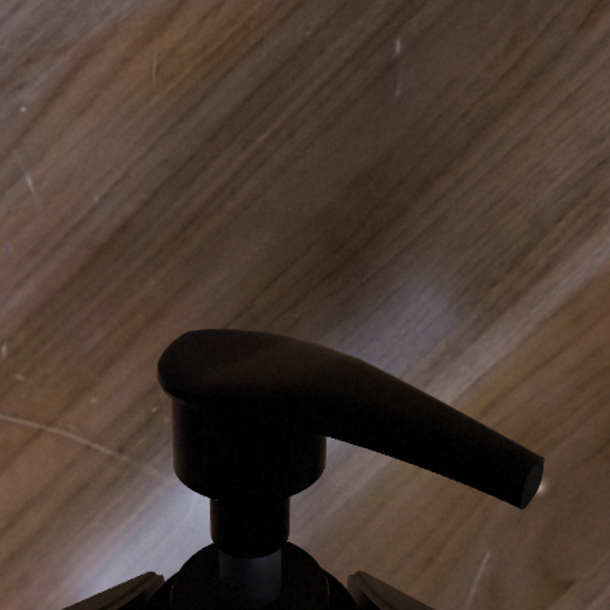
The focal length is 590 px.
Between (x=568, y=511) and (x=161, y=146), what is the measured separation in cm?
20.8

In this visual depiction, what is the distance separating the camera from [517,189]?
0.761 feet

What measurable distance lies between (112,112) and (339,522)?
7.16 inches

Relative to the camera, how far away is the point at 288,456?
61 millimetres

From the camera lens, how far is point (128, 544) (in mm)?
222

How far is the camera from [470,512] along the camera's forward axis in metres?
0.226

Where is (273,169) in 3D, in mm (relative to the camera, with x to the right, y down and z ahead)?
(-13, -54, 230)

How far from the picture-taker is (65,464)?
0.731ft

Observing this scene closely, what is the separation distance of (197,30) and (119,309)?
4.57 inches

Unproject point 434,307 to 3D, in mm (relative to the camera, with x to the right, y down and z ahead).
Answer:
(49, 0, 229)

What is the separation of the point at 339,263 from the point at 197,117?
8.1 centimetres

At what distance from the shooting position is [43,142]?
229 millimetres

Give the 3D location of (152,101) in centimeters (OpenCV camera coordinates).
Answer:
(-6.1, -8.2, 23.0)

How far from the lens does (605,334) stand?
0.230m

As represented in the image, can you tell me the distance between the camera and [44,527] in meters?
0.221

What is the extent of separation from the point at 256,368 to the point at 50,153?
0.668 feet

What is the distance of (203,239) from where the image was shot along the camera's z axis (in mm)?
228

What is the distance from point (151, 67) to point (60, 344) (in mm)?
115
